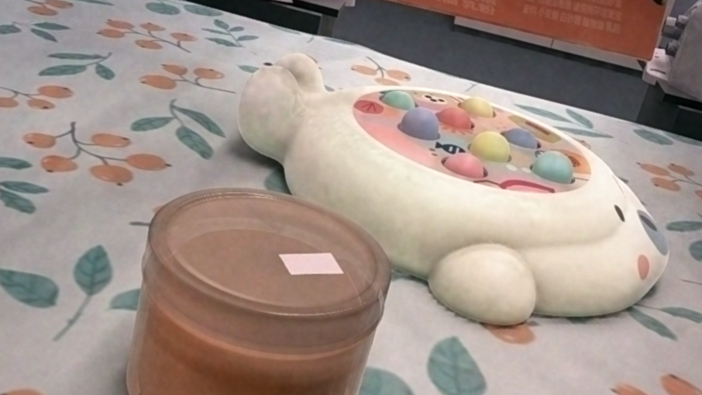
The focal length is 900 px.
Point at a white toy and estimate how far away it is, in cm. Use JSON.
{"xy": [590, 243], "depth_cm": 44.5}
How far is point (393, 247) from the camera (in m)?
0.442
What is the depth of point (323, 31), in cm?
96.0
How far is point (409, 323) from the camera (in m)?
0.403
